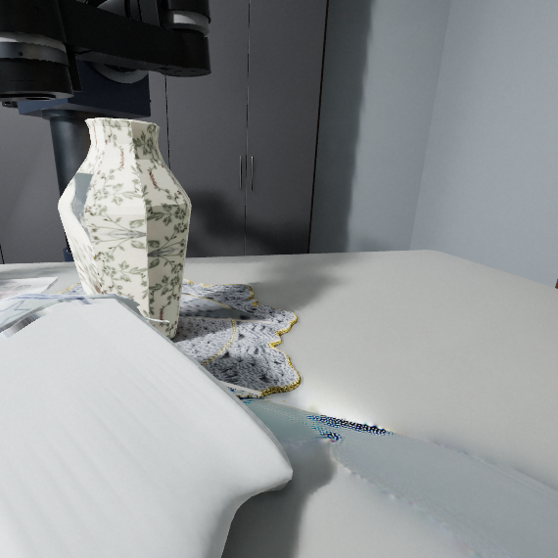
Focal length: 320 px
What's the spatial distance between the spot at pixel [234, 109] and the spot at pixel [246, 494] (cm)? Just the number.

199

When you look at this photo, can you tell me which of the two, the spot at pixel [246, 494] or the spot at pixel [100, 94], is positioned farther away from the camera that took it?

spot at pixel [100, 94]

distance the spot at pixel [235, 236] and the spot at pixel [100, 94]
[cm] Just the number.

144

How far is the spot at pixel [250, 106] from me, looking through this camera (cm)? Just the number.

184

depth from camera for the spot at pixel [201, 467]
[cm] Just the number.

18

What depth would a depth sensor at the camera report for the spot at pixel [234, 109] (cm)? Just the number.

182

